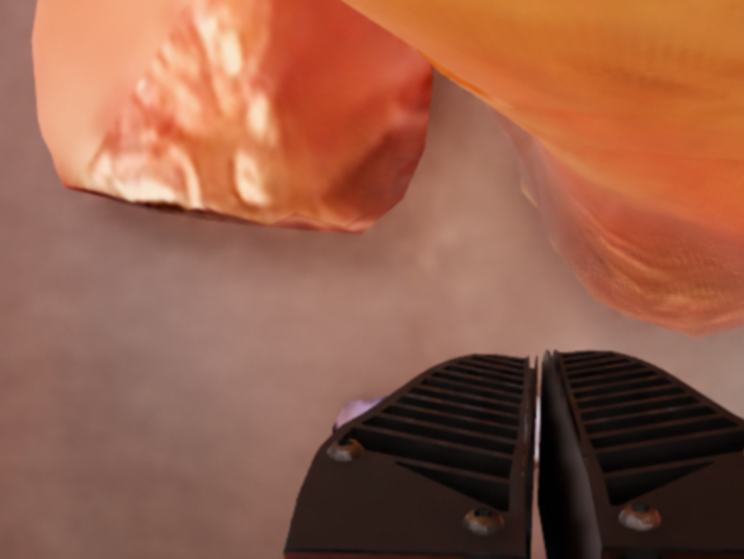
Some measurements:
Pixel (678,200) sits 99 millimetres from the gripper's fingertips.
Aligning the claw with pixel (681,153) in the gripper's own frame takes 26 millimetres right and 37 millimetres up.
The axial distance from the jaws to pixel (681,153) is 31 millimetres.
